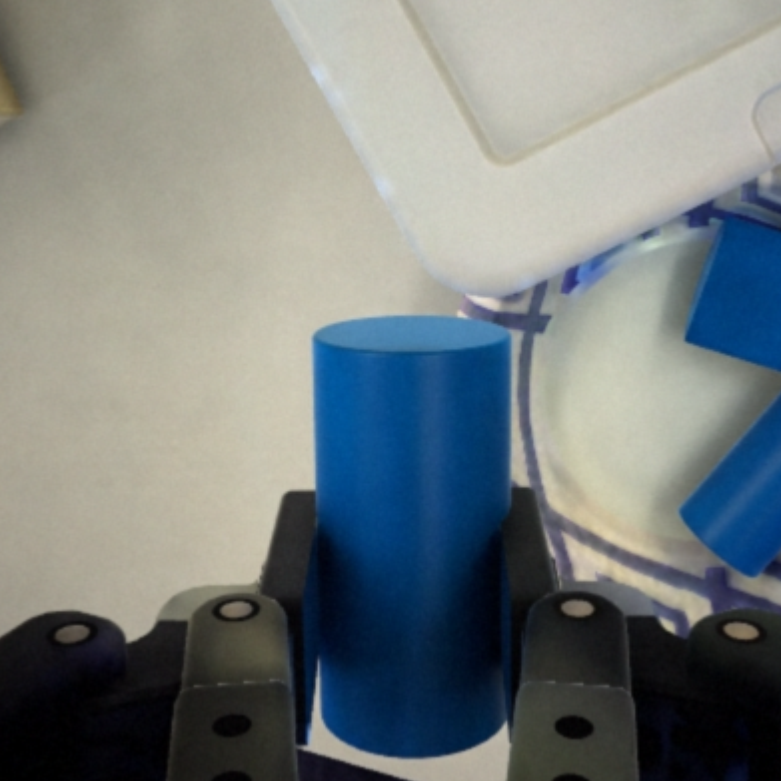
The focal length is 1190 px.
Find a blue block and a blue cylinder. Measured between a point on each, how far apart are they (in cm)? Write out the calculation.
Blue block: pixel (424, 466), depth ≈ 16.3 cm
Blue cylinder: pixel (720, 512), depth ≈ 33.7 cm
Difference across the image ≈ 9.1 cm
Depth difference = 33.7 − 16.3 = 17.4 cm
Straight-line distance = √(difference across the image² + depth difference²) = √(9.1² + 17.4²) = 19.6 cm
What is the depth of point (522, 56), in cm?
23.3
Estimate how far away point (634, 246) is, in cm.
35.0
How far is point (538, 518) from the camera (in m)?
0.174
